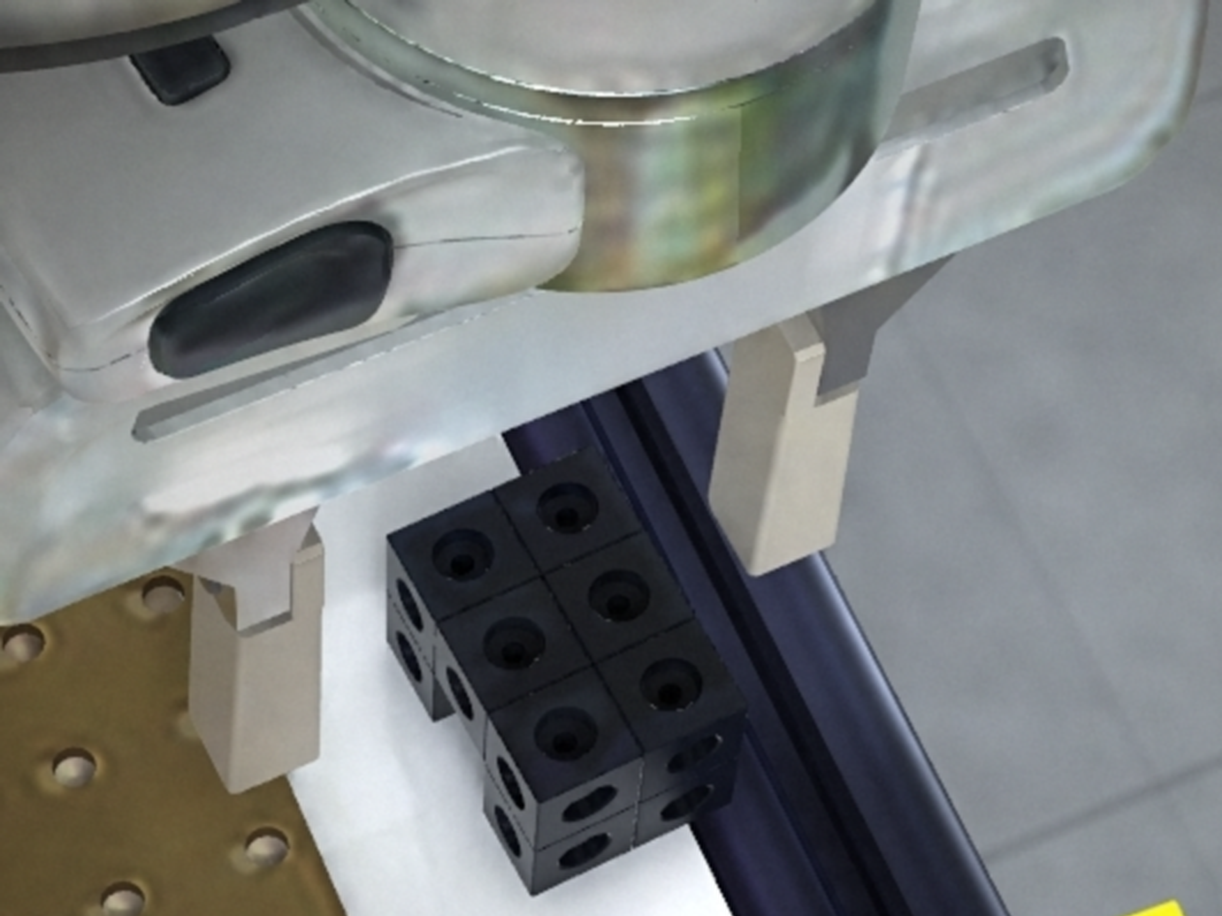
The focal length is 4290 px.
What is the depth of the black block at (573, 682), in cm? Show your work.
Actual span ~ 6.7 cm
Opposite edges: (469, 498), (660, 837)
Span in the image = sqrt((660 - 469)**2 + (837 - 498)**2) = 389 px
Depth = focal length * actual span / span in the image = 4290 * 6.7 / 389 = 73.9 cm
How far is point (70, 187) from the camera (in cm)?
51.7
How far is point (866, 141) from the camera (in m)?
0.552
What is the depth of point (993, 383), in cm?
193.8
